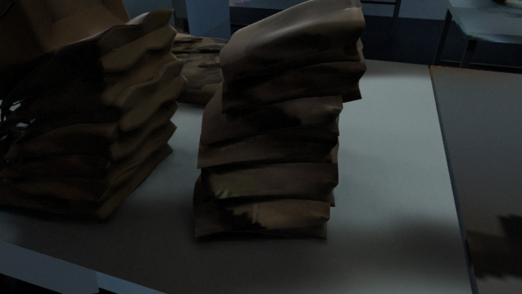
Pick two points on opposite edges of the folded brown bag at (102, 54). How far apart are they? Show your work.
Actual size ~ 32.8 cm
Edges: (10, 92), (171, 26)
Size in the image = sqrt((171 - 10)**2 + (92 - 26)**2) = 174 px
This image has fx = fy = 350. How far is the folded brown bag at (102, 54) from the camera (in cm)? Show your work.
Distance = focal length * actual size / size in the image = 350 * 32.8 / 174 = 66.0 cm
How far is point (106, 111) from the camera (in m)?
0.62
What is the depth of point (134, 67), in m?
0.67
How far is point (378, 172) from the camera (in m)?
0.79
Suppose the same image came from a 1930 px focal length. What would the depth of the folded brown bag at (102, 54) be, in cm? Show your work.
Distance = focal length * actual size / size in the image = 1930 * 32.8 / 174 = 363.8 cm
